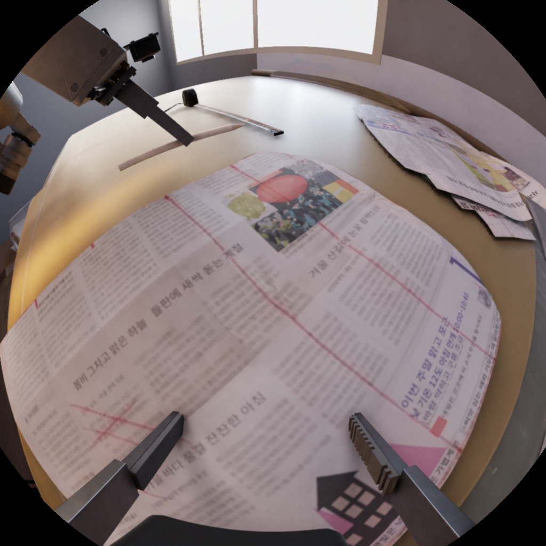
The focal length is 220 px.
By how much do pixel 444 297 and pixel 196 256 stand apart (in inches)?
7.55

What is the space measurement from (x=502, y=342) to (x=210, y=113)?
0.646 meters

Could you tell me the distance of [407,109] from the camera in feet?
1.700

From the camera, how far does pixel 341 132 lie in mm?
337

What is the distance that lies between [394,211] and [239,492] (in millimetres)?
251

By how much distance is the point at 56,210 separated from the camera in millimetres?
233

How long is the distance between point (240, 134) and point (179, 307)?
0.319m

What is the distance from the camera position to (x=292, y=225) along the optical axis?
169mm

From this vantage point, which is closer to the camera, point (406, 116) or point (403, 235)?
point (403, 235)

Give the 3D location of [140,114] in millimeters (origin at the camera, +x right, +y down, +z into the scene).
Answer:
(-117, -139, 137)

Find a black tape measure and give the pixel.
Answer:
(188, 102)

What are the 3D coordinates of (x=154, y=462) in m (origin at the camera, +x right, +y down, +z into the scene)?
(-0.050, 0.080, 0.061)

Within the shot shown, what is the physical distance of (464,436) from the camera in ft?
0.253

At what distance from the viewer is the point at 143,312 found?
0.120m

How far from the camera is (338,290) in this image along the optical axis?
0.481 ft

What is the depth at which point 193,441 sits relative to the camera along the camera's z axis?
0.301 feet

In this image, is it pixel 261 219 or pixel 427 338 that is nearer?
pixel 427 338

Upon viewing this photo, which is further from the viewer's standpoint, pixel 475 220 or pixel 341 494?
pixel 475 220
